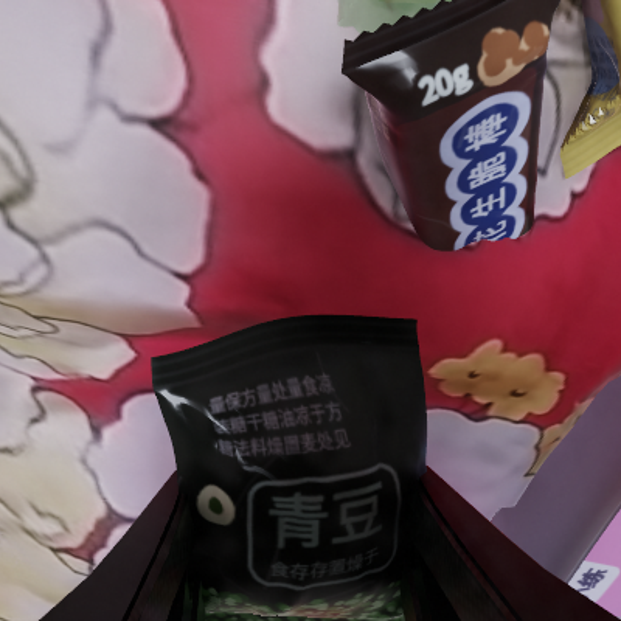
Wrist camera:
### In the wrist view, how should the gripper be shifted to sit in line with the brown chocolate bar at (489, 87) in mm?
right: 33 mm, up: 70 mm

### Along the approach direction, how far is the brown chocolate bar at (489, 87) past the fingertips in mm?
25 mm

